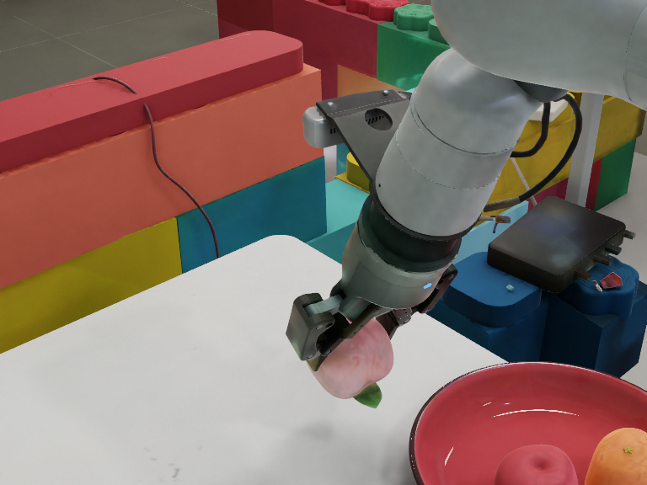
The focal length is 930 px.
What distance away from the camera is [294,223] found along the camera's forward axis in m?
1.556

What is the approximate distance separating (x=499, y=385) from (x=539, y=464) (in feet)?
0.506

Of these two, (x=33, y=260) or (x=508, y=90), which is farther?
(x=33, y=260)

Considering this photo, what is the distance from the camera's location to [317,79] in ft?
4.823

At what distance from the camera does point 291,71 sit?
1435mm

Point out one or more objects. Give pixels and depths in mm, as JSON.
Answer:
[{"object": "router", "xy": [537, 250], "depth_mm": 1436}]

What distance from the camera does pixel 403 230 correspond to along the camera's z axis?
610 millimetres

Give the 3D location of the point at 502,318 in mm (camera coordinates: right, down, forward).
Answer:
(266, 113, 1378)

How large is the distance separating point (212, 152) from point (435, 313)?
0.432 meters

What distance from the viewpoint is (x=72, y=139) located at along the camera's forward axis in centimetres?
121.4

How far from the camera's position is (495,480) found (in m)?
0.702

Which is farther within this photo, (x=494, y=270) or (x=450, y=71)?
(x=494, y=270)

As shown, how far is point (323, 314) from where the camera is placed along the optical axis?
68.4 cm

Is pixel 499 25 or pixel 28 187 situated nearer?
pixel 499 25

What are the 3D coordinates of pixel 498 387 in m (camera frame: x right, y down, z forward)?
(0.160, 0.133, 0.850)

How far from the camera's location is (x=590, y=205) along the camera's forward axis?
2.258 metres

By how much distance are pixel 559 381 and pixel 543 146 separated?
1223 millimetres

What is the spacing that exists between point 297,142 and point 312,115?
83.4 cm
